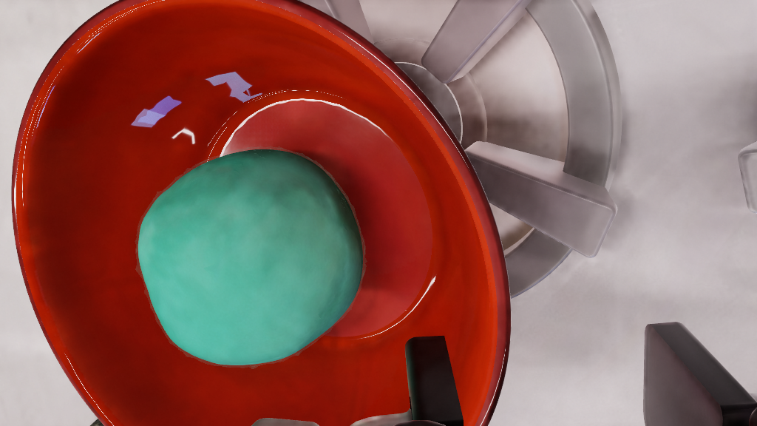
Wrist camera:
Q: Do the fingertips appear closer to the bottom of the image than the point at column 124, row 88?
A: Yes.
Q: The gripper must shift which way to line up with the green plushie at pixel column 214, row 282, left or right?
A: Left.
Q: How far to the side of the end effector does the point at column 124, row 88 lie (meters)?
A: Left 0.106 m.
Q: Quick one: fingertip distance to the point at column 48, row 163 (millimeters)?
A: 170 mm.
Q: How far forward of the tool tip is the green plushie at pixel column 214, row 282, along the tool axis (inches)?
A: 2.7 in.
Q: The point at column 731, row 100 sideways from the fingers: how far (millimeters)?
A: Right 70 mm.
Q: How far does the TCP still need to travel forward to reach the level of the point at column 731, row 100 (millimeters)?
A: 92 mm.
